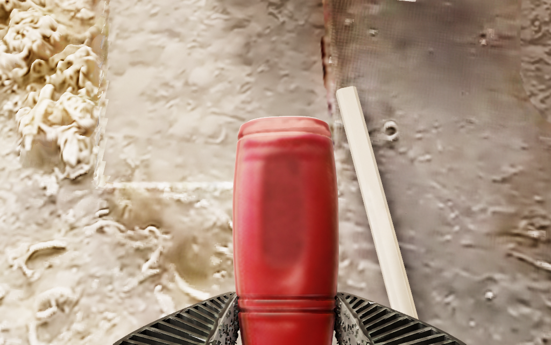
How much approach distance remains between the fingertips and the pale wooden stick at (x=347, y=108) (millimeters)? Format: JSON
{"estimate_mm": 98}
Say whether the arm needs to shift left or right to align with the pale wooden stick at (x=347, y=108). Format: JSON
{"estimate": "right"}
